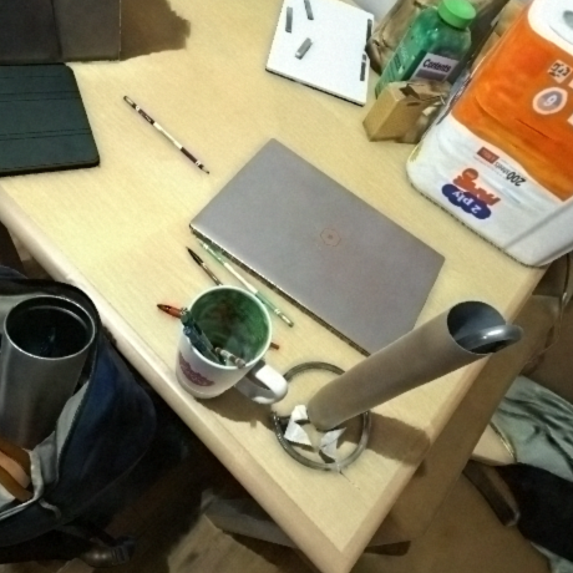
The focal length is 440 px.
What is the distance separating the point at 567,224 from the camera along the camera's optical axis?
0.710m

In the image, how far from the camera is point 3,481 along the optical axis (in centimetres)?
39.2

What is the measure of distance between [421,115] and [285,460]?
62.0cm

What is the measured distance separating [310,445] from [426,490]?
0.783 feet

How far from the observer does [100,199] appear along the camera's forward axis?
0.589 metres

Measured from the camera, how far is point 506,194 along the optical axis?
2.361 feet

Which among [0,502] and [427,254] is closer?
[0,502]

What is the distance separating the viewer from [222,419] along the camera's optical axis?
51.2 cm

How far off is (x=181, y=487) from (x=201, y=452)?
0.104 m

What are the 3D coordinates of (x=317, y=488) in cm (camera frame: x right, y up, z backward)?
(3.5, -24.0, -51.3)

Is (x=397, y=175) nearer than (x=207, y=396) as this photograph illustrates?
No

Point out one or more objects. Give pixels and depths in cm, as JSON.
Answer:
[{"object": "silver laptop", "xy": [298, 221], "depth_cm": 66.0}, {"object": "flat white slab", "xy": [331, 37], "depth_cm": 90.8}, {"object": "brown tube", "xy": [432, 340], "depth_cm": 31.7}]

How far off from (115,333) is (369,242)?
396 mm

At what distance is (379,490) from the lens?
53.7 cm

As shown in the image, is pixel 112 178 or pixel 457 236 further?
pixel 457 236

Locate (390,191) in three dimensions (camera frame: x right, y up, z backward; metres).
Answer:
(0.178, 0.165, -0.779)

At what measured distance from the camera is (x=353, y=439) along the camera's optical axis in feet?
1.821

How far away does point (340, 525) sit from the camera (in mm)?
503
